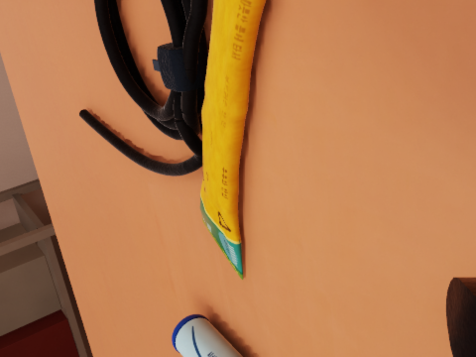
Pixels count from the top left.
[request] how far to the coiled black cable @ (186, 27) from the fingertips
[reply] 12.2 centimetres
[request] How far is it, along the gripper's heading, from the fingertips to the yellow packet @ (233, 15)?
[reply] 9.2 centimetres
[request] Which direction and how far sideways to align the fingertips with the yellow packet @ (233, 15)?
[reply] Left 1.7 centimetres
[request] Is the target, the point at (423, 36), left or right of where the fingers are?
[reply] Right
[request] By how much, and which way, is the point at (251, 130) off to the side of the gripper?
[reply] Left 1.3 centimetres
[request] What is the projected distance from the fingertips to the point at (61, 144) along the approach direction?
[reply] 29.1 centimetres
